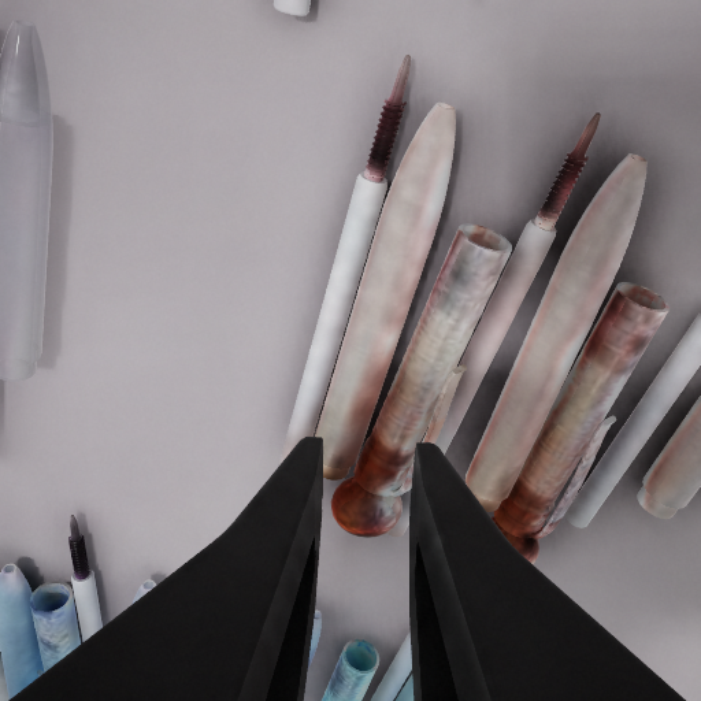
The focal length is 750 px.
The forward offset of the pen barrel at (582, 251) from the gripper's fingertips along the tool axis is 42mm.
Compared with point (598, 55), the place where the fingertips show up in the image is lower.
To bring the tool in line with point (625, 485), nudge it right.
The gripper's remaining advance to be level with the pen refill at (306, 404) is 45mm.
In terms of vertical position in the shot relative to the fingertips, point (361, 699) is further down.
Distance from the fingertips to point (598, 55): 82mm.
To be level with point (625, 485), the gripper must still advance 52mm.
